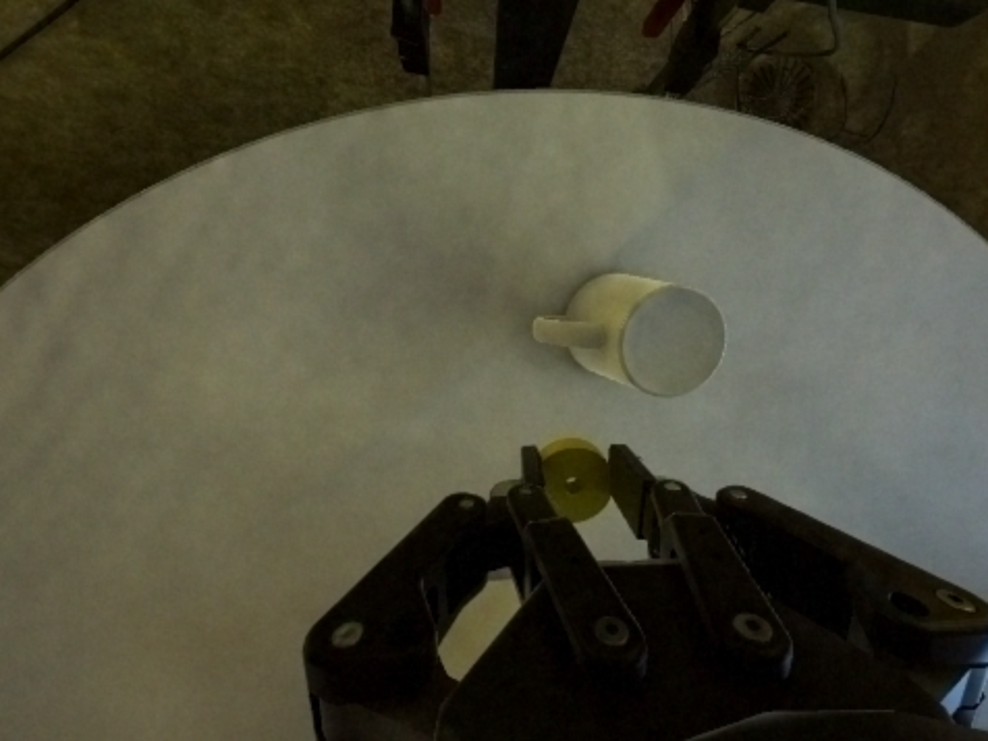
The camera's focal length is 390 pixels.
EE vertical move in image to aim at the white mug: up
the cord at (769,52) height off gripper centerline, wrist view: 27.7 cm up
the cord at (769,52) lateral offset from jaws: 20.9 cm to the right
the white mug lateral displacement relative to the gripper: 4.8 cm to the right
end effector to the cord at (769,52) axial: 22.4 cm
